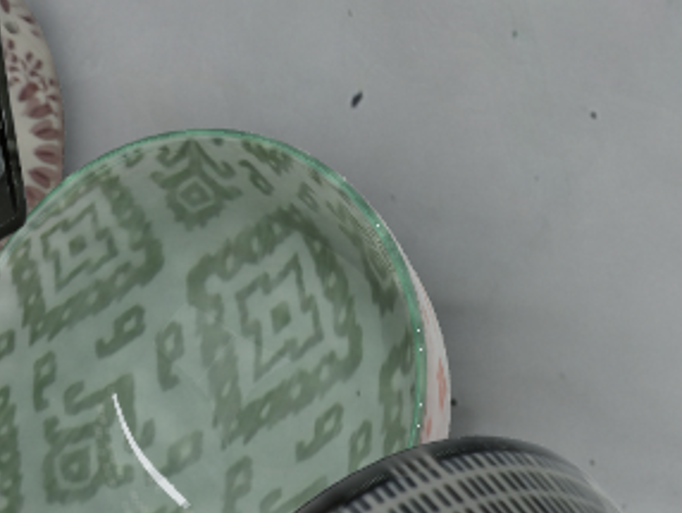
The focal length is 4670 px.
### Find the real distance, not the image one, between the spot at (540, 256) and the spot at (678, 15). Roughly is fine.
0.06 m

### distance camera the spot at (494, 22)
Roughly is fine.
1.04 m

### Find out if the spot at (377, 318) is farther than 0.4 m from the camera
Yes

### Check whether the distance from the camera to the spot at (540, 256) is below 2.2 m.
Yes

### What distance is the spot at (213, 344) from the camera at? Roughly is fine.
1.04 m

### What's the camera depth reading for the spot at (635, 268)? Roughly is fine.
1.01 m

